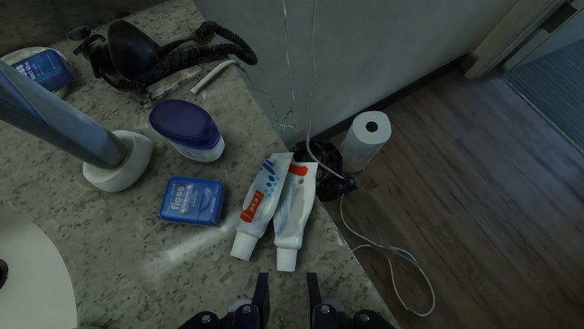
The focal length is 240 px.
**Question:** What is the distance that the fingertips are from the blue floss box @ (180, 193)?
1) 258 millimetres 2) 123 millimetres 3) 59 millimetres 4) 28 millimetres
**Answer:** 2) 123 millimetres

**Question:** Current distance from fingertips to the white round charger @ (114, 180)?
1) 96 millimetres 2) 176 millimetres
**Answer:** 2) 176 millimetres

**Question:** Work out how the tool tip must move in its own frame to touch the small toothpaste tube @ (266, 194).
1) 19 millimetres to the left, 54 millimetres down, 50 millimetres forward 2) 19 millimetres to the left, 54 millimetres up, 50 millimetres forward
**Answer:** 2) 19 millimetres to the left, 54 millimetres up, 50 millimetres forward

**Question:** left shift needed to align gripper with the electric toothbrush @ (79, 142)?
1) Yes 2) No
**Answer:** 1) Yes

